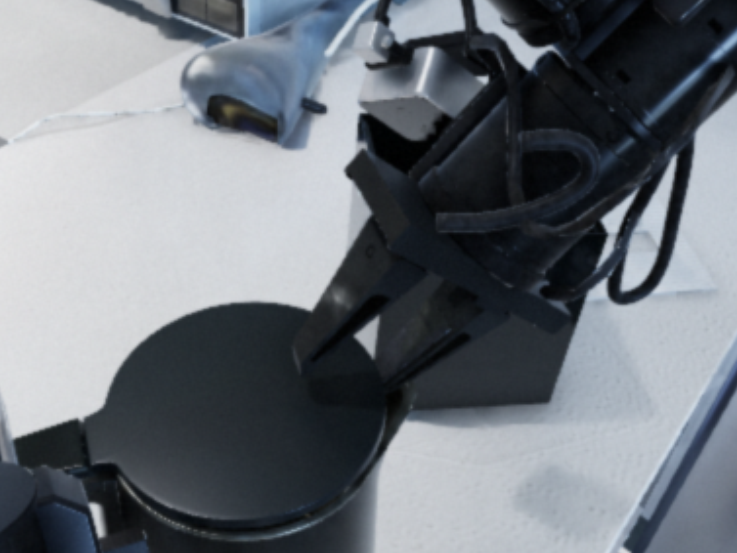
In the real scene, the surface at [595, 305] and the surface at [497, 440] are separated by 17 cm, point to point.
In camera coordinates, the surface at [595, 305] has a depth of 71 cm.
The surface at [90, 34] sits 96 cm from the camera.
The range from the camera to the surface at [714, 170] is 87 cm.
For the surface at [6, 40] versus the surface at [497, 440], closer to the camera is the surface at [497, 440].
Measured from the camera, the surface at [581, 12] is 29 cm away.
